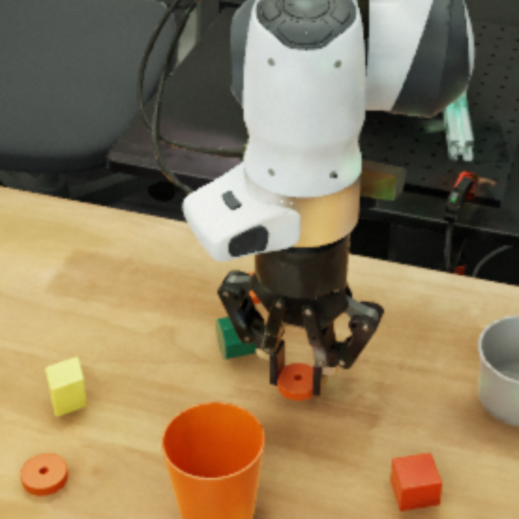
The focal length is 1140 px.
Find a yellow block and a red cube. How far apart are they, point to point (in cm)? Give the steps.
Yellow block: at (64, 398), depth ≈ 96.2 cm
Red cube: at (418, 489), depth ≈ 88.9 cm
Difference across the image ≈ 29.9 cm
Depth difference = 96.2 - 88.9 = 7.3 cm
Straight-line distance = √(difference across the image² + depth difference²) = √(29.9² + 7.3²) = 30.8 cm
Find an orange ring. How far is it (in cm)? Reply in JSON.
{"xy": [293, 373], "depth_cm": 98.8}
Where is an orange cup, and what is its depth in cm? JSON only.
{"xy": [225, 486], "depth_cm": 82.4}
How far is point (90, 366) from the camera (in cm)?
102.0
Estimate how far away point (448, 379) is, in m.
1.019
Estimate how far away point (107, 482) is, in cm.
91.8
